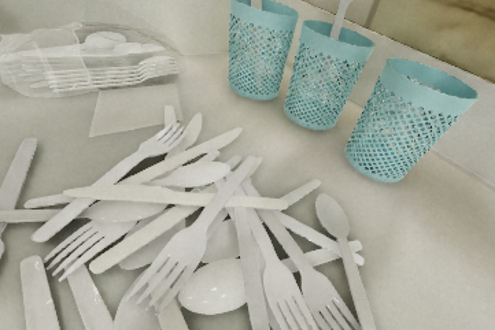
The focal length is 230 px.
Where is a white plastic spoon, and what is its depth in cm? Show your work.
Location: (224, 296)
Edge pixels: (179, 292), (244, 282)
Span in the image = sqrt((244 - 179)**2 + (292 - 282)**2) = 66 px
Real span ~ 4.0 cm
Depth = focal length * real span / span in the image = 230 * 4.0 / 66 = 13.9 cm
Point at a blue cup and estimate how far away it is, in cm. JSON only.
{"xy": [281, 22], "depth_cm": 27.8}
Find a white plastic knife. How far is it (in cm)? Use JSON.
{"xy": [184, 199], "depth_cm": 17.6}
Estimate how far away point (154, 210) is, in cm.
17.1
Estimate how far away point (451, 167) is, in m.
0.339
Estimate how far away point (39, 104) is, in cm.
24.0
